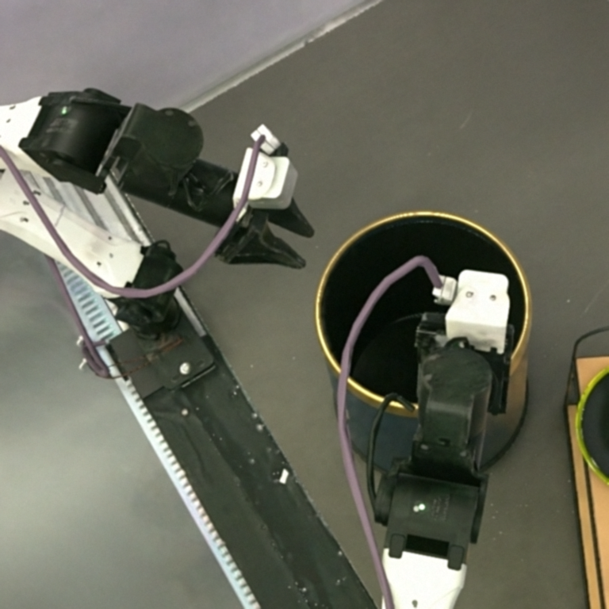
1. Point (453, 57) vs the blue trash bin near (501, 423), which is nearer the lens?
The closer one is the blue trash bin near (501, 423).
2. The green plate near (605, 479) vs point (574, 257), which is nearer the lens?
The closer one is the green plate near (605, 479).
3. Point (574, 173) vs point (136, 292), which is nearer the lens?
The closer one is point (136, 292).
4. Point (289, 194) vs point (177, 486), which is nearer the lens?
The closer one is point (289, 194).
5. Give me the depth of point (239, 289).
Roughly 1.65 metres.
